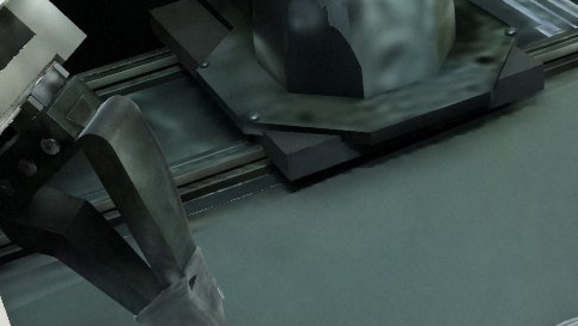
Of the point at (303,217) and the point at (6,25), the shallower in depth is the point at (6,25).
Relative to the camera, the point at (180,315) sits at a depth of 32.1cm.
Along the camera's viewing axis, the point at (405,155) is 73.2cm out.
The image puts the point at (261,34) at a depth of 75.4cm.
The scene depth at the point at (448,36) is 75.7cm.
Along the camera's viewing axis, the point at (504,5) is 90.4cm out.
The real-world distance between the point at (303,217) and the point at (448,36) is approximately 16.6cm.
